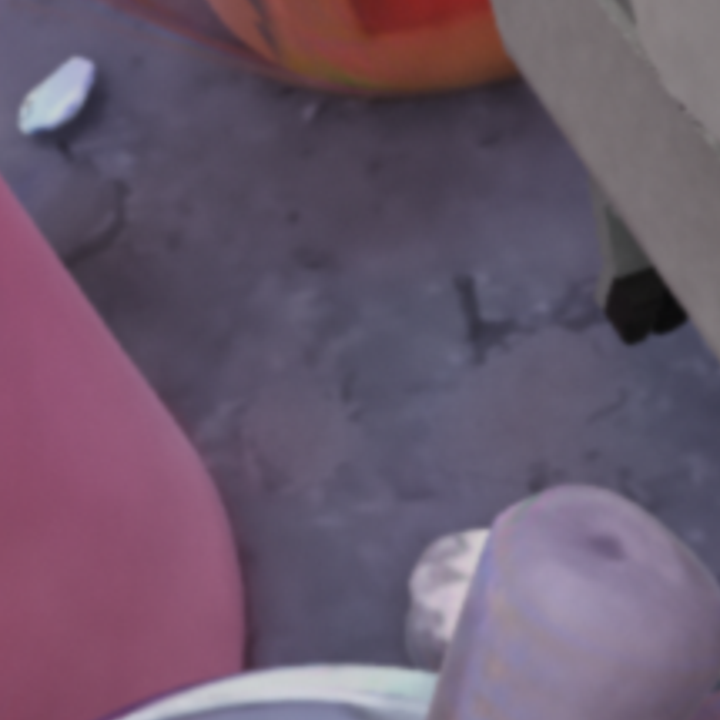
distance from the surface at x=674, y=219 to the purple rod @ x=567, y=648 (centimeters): 12
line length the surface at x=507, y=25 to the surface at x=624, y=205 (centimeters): 5
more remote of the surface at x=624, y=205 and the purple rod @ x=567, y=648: surface at x=624, y=205
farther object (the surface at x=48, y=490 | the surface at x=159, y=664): surface at x=159, y=664
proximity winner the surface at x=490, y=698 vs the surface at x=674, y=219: surface at x=490, y=698
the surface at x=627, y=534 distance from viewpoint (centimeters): 12
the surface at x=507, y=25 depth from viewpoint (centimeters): 25
